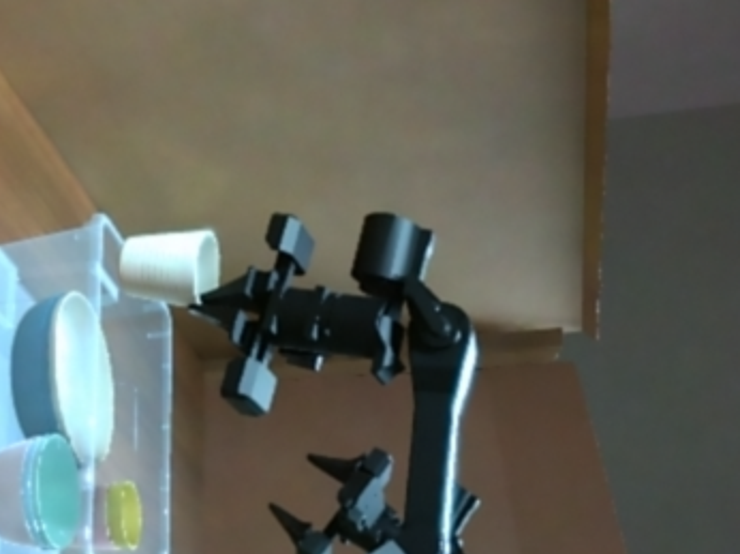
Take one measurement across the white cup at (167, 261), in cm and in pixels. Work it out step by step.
Physical size ≈ 6.7 cm
Endpoints: (167, 233), (167, 303)
Size in the image = 303 - 233 = 70 px
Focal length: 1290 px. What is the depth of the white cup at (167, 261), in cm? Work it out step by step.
Depth = focal length * physical size / size in the image = 1290 * 6.7 / 70 = 123.5 cm
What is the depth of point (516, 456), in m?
2.170
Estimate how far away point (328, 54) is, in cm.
148.0
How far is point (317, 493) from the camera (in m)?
2.224
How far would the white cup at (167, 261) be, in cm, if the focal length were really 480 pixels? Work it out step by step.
Depth = focal length * physical size / size in the image = 480 * 6.7 / 70 = 45.9 cm
